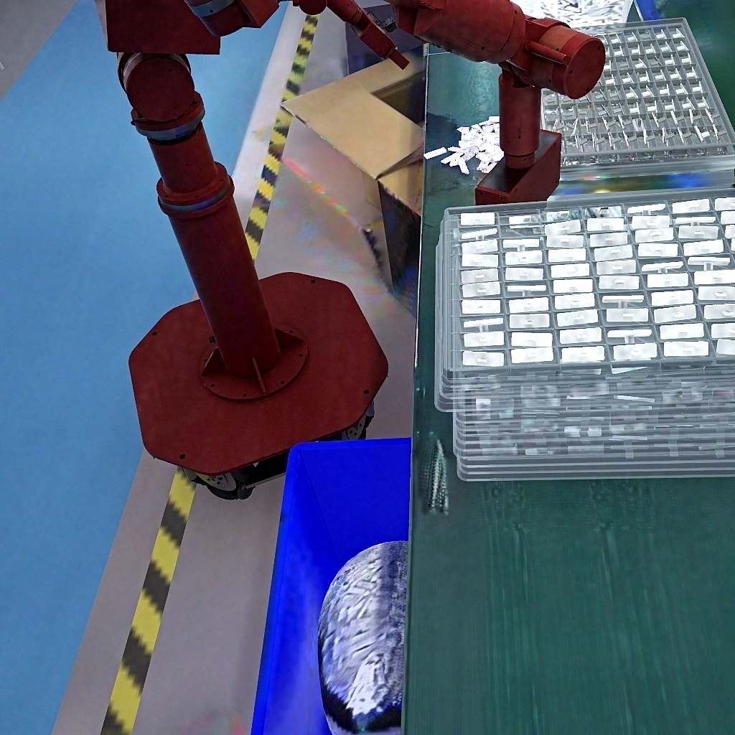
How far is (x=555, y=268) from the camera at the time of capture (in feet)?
2.556

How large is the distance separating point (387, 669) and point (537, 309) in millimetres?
674

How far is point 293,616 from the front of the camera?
4.252 ft

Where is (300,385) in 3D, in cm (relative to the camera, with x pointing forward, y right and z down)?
(176.0, -14.9, 4.1)

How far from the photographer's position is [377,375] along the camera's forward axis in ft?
5.739

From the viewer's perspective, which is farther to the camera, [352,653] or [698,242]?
[352,653]

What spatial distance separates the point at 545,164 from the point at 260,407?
0.955 m

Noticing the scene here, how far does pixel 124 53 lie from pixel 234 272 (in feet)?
1.481

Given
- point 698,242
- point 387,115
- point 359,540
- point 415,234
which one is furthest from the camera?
point 387,115

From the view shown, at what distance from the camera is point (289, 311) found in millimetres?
1934

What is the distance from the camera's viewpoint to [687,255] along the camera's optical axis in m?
0.777

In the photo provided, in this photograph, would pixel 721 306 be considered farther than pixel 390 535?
No

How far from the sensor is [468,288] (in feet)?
2.548

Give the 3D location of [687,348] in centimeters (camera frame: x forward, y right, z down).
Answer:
(67.9, 27.4, -1.6)

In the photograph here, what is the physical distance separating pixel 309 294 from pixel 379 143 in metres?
0.445

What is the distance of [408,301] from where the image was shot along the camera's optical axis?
7.129 feet

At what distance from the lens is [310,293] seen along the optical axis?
1.970 metres

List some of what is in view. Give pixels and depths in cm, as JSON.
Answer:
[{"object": "filled tray", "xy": [581, 289], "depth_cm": 76.1}]
